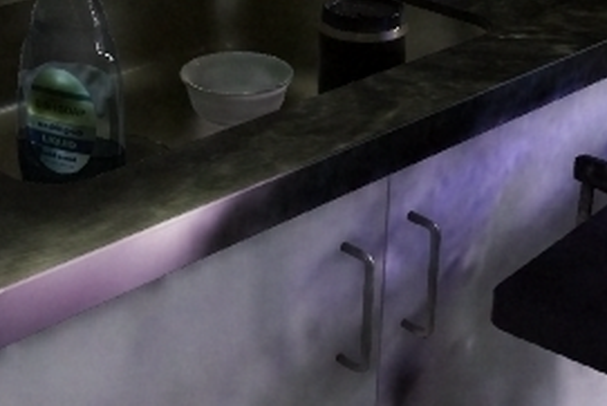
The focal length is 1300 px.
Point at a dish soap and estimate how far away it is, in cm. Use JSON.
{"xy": [68, 90], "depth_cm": 110.9}
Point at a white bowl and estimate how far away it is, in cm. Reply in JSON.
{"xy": [254, 77], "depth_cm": 140.7}
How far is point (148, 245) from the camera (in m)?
0.841
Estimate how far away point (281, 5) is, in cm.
144.2
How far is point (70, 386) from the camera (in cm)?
84.0
